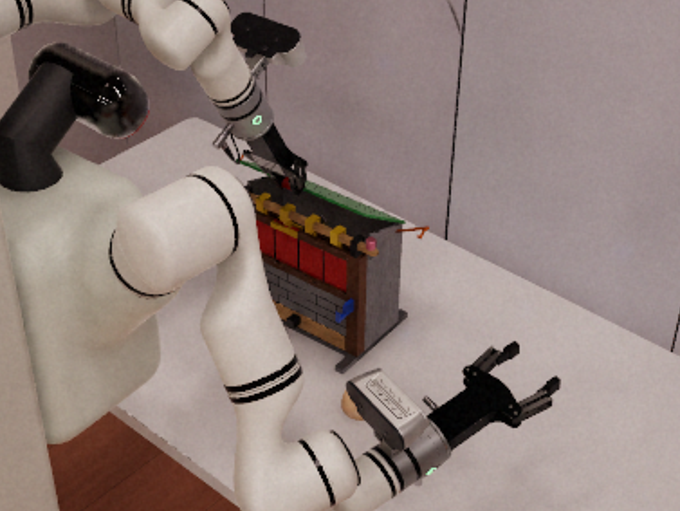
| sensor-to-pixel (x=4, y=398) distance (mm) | 1150 |
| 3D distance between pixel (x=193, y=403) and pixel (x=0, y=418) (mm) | 497 |
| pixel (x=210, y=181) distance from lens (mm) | 1047 |
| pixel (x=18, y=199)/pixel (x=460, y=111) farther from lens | pixel (x=460, y=111) |
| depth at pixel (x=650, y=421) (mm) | 1622 |
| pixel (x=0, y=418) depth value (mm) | 1157 |
